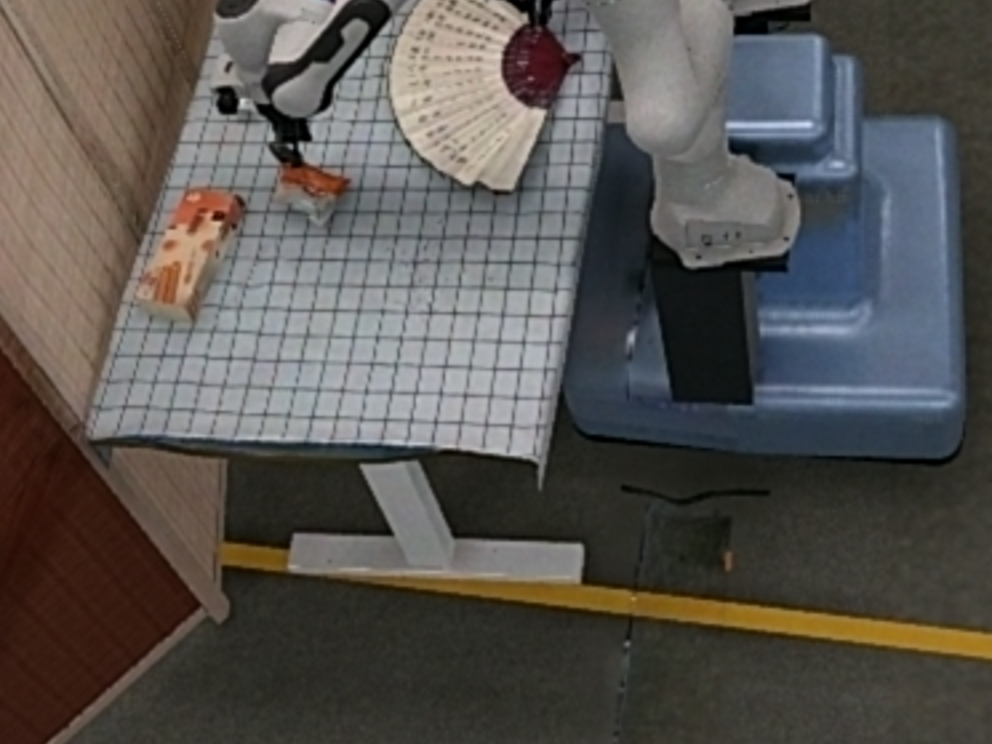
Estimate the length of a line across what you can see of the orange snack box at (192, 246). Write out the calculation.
Physical size ≈ 22.2 cm
Edge pixels: (162, 317), (216, 192)
Size in the image = √((216 - 162)² + (317 - 192)²) = 136 px
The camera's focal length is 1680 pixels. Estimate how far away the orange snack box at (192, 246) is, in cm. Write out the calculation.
Depth = focal length × physical size / size in the image = 1680 × 22.2 / 136 = 274.2 cm
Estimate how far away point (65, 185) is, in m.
2.640
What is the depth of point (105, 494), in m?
2.718
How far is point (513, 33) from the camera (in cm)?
282.5
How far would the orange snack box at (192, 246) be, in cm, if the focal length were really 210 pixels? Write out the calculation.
Depth = focal length × physical size / size in the image = 210 × 22.2 / 136 = 34.3 cm
